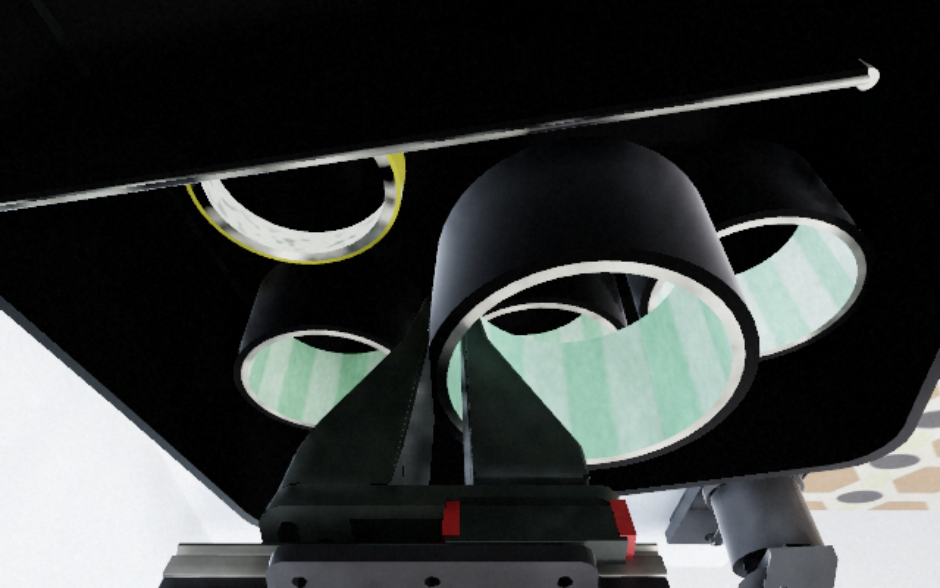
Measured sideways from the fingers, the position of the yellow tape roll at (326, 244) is 6.0 cm to the left.
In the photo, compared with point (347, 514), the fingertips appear higher.
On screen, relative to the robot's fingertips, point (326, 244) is higher.
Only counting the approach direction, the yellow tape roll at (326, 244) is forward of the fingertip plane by 9.5 cm.
